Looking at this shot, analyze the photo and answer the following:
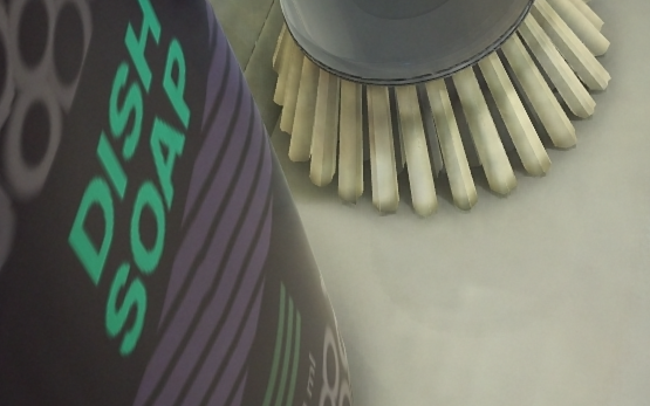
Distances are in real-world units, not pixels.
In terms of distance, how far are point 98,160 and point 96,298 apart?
0.016 metres

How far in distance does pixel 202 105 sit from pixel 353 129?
0.088m

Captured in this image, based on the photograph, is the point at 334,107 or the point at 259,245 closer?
the point at 259,245

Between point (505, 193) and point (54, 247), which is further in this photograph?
point (505, 193)

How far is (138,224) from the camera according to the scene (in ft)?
0.541

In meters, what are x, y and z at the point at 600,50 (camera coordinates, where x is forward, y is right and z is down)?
(0.289, 0.058, -0.032)

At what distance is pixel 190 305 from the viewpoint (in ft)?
0.591

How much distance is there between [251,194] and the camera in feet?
0.670

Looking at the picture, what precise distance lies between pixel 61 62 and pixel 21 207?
0.053 feet

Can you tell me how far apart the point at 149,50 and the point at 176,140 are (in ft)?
0.046

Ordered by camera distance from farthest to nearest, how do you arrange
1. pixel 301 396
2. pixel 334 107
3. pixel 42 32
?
pixel 334 107, pixel 301 396, pixel 42 32

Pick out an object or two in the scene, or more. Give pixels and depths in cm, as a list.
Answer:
- dish brush [467,13]: 24.8 cm

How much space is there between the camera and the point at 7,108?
0.130 meters

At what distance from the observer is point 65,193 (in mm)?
144

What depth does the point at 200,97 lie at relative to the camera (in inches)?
7.39

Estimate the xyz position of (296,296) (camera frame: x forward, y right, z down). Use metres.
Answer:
(0.222, -0.005, 0.015)

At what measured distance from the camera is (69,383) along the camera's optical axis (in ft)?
0.495

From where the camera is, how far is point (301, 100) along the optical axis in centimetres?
28.1
